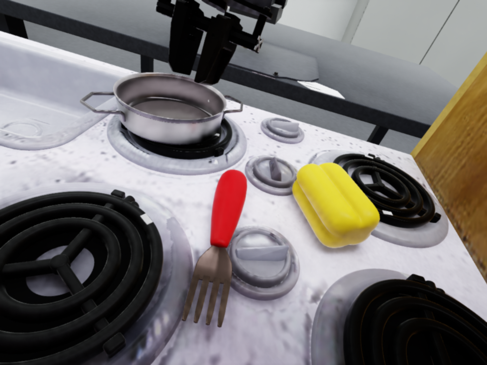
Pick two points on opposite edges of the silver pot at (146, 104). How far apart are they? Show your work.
Real span ≈ 11.5 cm
Edge pixels: (92, 91), (221, 120)
Apparent span = √((221 − 92)² + (120 − 91)²) = 132 px
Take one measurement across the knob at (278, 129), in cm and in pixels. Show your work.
Real span ≈ 5.4 cm
Edge pixels: (260, 124), (304, 136)
Apparent span = √((304 − 260)² + (136 − 124)²) = 46 px
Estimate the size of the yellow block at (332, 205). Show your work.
Real span ≈ 7.0 cm
Edge pixels: (300, 168), (362, 241)
Apparent span = √((362 − 300)² + (241 − 168)²) = 96 px
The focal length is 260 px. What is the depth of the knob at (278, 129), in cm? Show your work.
Depth = focal length × real span ÷ apparent span = 260 × 5.4 ÷ 46 = 30.5 cm
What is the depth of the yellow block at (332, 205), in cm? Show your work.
Depth = focal length × real span ÷ apparent span = 260 × 7.0 ÷ 96 = 19.0 cm
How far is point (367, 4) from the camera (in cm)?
153.4
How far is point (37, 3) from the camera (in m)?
0.507
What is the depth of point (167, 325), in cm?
12.7
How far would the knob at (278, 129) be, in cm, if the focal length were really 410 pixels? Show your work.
Depth = focal length × real span ÷ apparent span = 410 × 5.4 ÷ 46 = 48.1 cm
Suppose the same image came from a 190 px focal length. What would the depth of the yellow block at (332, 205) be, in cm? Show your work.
Depth = focal length × real span ÷ apparent span = 190 × 7.0 ÷ 96 = 13.9 cm
